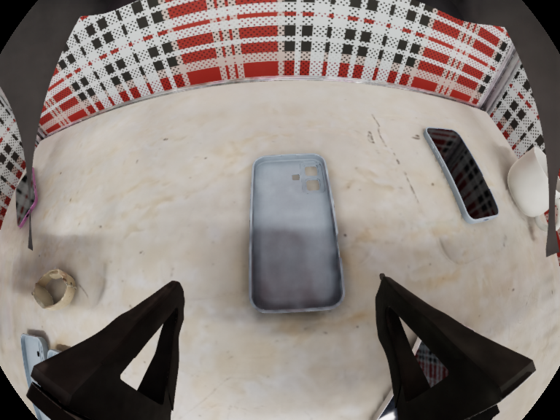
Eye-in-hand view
Operator: The blue phone case at 281,219 — how wide is it in reality, in m? Number only.
Robot: 0.074
Operator: For this image, determine the depth of the blue phone case at 281,219. Give it in m. Number only.
Robot: 0.197
Operator: how far away is the black phone at 461,173 from the camera in this shot
Give it in m. Number only.
Robot: 0.214
Operator: camera to the beige wristwatch distance pls
Give it in m. Number only.
Robot: 0.146
